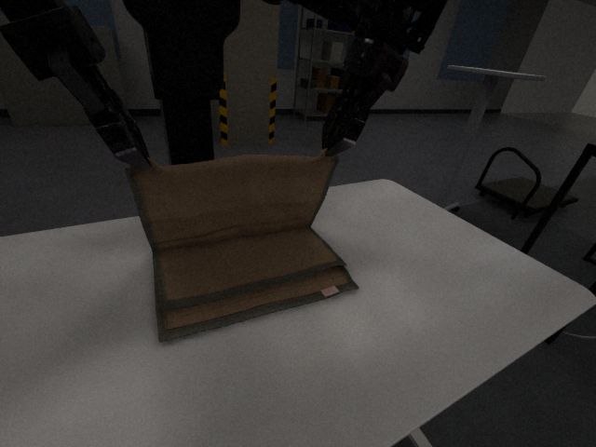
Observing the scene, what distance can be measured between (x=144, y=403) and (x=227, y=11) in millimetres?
790

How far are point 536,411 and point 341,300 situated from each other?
1.269 meters

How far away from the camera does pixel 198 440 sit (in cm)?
30.3

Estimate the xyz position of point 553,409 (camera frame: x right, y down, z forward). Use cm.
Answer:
(103.7, 75.3, 116.5)

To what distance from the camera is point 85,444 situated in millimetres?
291

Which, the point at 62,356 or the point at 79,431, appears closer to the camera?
the point at 79,431

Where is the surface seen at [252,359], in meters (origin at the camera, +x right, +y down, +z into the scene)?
(-0.060, 0.182, 0.384)

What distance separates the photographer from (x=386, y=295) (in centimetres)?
50.6

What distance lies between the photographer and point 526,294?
53.8 centimetres

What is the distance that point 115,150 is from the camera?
0.331 meters

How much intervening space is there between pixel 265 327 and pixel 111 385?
198mm

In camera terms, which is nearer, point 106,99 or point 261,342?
point 106,99

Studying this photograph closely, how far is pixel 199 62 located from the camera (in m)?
0.734

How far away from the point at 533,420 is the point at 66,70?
66.33 inches

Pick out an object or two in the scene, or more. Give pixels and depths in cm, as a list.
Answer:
- brown fabric (264, 250): 57.7 cm

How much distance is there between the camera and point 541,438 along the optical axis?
1.069 m

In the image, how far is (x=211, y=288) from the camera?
477 millimetres

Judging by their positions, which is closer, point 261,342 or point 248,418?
point 248,418
